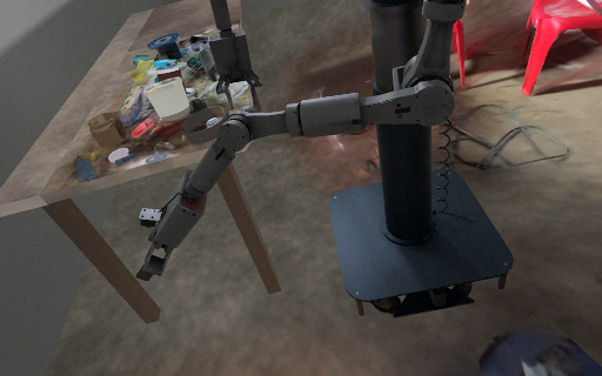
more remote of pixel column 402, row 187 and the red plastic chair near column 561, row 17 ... The red plastic chair near column 561, row 17
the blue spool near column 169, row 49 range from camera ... 149 centimeters
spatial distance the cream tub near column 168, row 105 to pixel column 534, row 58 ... 201 centimeters
